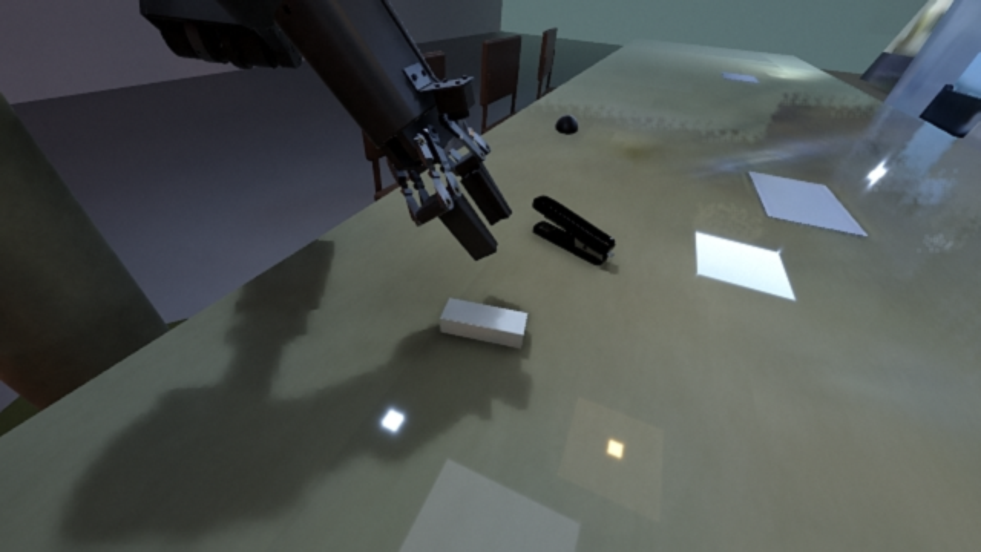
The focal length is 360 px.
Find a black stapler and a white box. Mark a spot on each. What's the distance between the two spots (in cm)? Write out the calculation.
Black stapler: at (589, 238), depth ≈ 44.7 cm
White box: at (512, 328), depth ≈ 33.4 cm
Offset across the image ≈ 14.0 cm
Depth offset = 44.7 − 33.4 = 11.3 cm
Distance = √(offset across the image² + depth offset²) = √(14.0² + 11.3²) = 18.0 cm
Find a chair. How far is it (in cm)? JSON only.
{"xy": [492, 68], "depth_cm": 169.6}
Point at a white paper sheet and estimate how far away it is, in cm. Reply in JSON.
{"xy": [826, 213], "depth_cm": 61.6}
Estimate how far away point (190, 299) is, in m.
1.395
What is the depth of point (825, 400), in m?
0.320
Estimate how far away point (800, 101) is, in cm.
138.6
